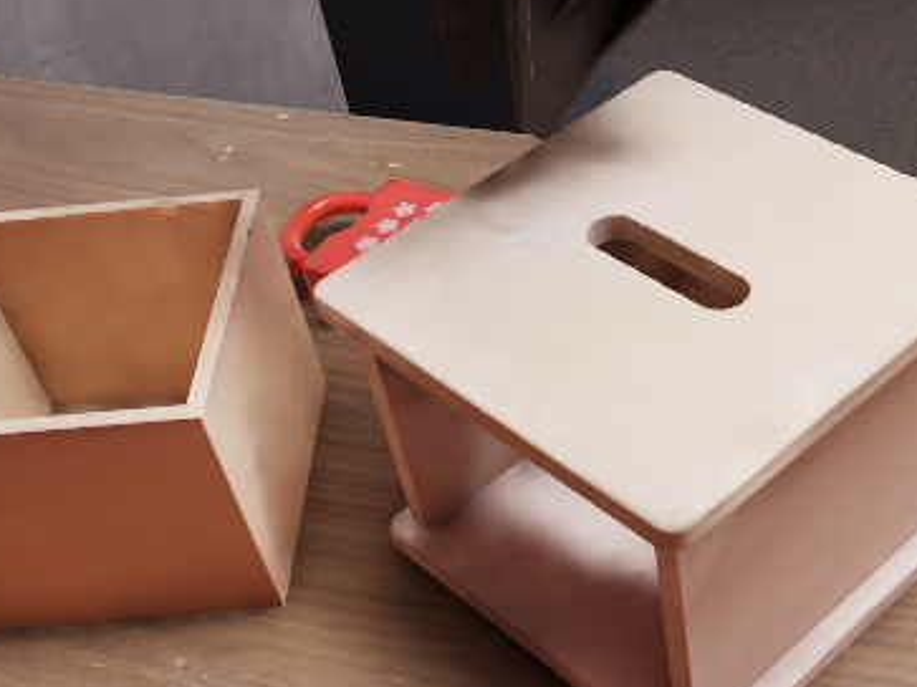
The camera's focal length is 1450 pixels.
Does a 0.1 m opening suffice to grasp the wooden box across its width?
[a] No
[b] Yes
[a] No
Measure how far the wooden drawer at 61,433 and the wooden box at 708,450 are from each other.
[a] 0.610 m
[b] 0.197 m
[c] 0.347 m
[b] 0.197 m
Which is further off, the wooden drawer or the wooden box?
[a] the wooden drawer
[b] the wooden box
[a] the wooden drawer
